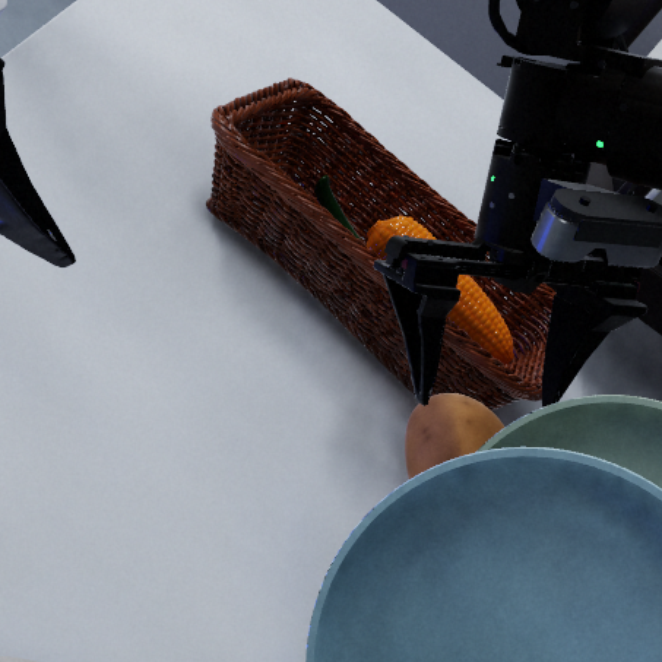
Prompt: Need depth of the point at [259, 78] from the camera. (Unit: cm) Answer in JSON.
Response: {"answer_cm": 132.0}

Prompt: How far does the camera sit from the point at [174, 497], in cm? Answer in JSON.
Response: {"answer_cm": 80.9}

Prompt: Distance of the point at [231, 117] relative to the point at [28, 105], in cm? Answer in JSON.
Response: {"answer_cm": 13.2}

